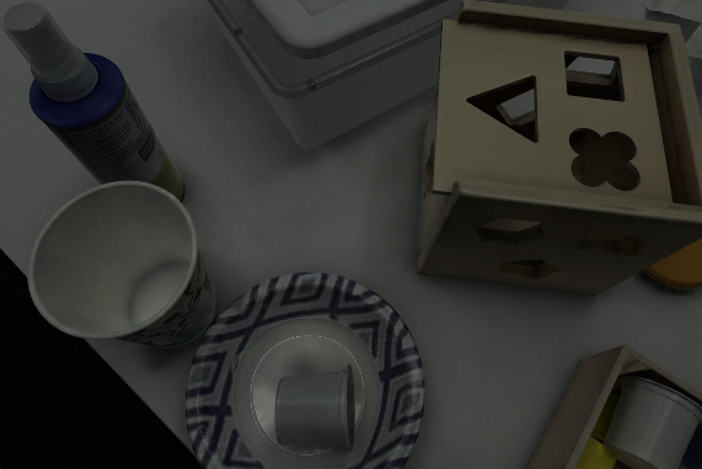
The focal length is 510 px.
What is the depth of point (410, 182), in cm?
42.6
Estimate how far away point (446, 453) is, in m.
0.341
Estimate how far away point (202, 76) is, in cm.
46.2
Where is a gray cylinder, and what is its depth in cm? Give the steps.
Pixel: (299, 403)
Edges: (275, 408), (354, 408)
Apparent size = 354 − 275 = 79 px
Physical size ≈ 5.1 cm
Depth = focal length × physical size ÷ apparent size = 510 × 5.1 ÷ 79 = 32.9 cm
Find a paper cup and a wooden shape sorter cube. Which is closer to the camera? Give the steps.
Paper cup: at (140, 241), depth ≈ 34.4 cm
Wooden shape sorter cube: at (558, 222), depth ≈ 28.0 cm
Comparison: 28.0 < 34.4
Answer: wooden shape sorter cube
